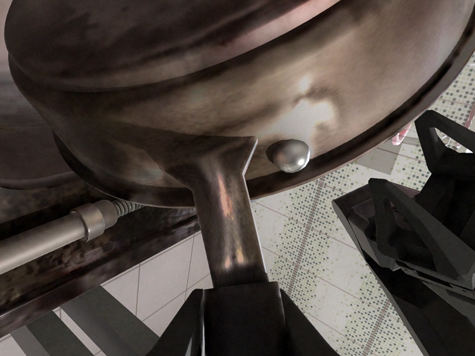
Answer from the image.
Compute the distance along the gripper's forward axis from the finger tips to the metallic cylinder. Answer: 5.2 in
I'm aiming for the metallic cylinder: left or right from here? Answer: left
